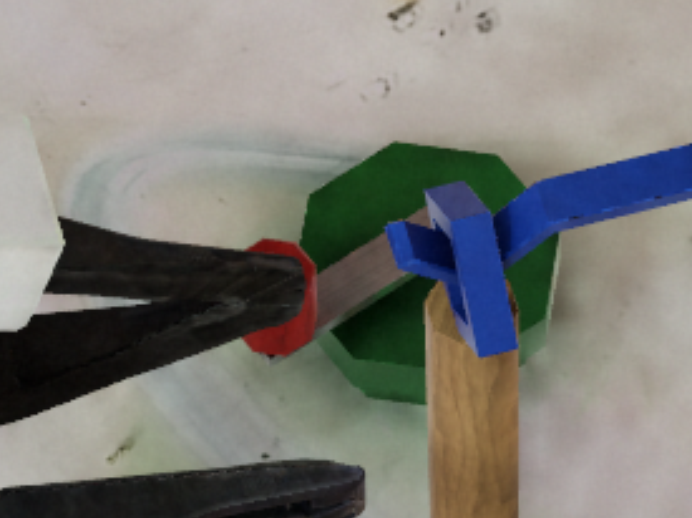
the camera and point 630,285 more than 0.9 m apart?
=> Yes.
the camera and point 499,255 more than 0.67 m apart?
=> Yes.
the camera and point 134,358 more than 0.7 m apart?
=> Yes.
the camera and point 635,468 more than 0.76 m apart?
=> Yes.
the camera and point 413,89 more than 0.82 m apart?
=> Yes.
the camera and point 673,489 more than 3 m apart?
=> No.
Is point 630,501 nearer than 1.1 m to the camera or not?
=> No.
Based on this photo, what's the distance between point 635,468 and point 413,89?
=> 0.12 m.
